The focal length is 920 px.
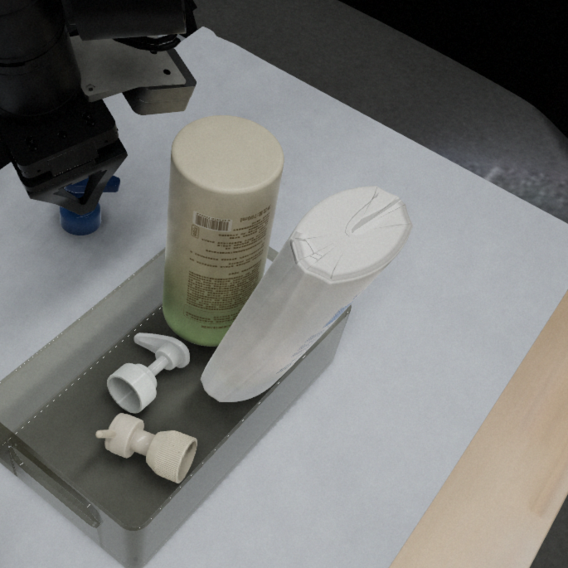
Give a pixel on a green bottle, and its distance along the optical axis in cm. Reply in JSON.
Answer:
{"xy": [226, 154], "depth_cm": 62.8}

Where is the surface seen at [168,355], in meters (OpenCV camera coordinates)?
(-0.092, 0.057, 0.729)

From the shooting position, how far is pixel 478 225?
35.83 inches

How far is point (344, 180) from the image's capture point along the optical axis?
0.926 m

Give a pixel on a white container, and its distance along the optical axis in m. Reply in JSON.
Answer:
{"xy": [300, 270], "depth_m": 0.550}

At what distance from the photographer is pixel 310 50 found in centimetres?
203.7

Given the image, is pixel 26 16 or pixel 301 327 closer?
pixel 26 16

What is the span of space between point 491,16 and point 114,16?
1.615 metres

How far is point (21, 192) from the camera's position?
856mm

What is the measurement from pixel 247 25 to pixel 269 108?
115.5 centimetres

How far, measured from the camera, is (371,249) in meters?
0.578

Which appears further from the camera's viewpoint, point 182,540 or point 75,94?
point 182,540

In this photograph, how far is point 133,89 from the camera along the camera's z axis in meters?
0.595

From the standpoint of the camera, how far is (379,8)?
211.8 centimetres

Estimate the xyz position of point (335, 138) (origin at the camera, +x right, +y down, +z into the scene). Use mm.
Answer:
(54, -152, 964)

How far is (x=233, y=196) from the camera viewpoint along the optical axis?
0.608 meters

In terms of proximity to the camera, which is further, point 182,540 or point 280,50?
point 280,50

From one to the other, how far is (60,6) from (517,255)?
0.528 metres

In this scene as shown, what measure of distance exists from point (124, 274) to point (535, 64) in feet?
4.610
